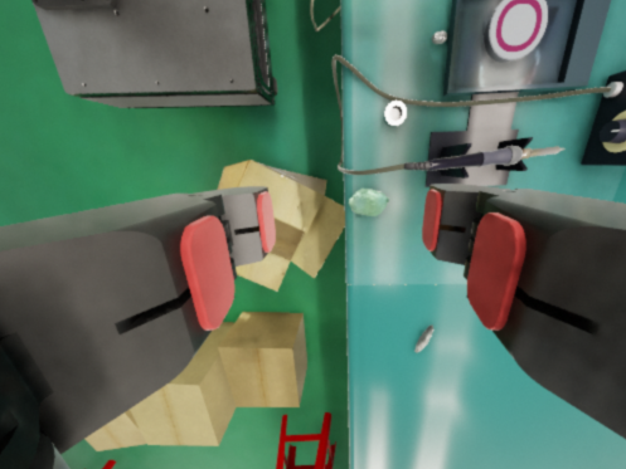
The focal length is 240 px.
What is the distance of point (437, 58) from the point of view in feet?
1.043

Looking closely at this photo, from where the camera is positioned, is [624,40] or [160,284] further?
[624,40]

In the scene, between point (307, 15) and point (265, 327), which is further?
point (265, 327)

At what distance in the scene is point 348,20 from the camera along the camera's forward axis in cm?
32.5

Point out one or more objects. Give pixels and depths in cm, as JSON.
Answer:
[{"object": "carton", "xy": [272, 372], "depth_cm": 111.8}, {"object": "cord", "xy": [374, 88], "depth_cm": 33.5}, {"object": "dark soldering iron", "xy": [514, 154], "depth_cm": 26.5}, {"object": "knob", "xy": [625, 127], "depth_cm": 25.1}]

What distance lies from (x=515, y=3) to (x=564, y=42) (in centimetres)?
8.6

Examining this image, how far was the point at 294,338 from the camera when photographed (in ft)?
3.699

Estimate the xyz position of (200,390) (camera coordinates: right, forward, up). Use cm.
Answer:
(-46.0, 101.6, -67.6)

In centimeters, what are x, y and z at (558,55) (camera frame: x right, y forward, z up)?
(31.5, 29.1, 22.3)

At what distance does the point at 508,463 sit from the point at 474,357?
14.76 inches

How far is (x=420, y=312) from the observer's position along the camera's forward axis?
16.36 inches

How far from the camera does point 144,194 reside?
127.4cm

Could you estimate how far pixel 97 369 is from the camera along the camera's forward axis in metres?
0.053

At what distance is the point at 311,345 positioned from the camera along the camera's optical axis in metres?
1.389

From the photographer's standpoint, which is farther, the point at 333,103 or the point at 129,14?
the point at 333,103

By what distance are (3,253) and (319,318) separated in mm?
1384

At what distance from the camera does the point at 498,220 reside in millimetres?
64

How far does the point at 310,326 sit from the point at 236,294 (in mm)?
453
